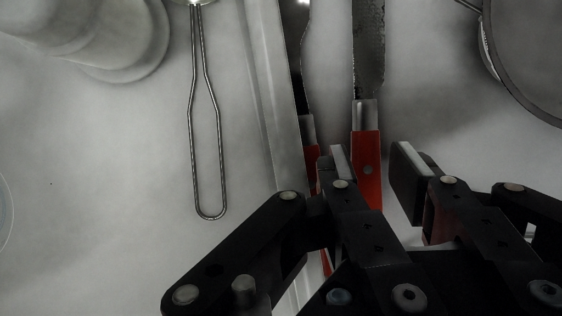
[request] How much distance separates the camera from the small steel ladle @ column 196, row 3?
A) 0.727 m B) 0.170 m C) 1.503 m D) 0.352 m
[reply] B
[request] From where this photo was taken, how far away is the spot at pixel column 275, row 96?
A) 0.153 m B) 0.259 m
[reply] A
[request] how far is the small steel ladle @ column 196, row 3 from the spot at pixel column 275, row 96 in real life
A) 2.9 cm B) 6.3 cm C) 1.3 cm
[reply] B
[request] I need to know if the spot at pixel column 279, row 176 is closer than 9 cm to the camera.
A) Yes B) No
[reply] B
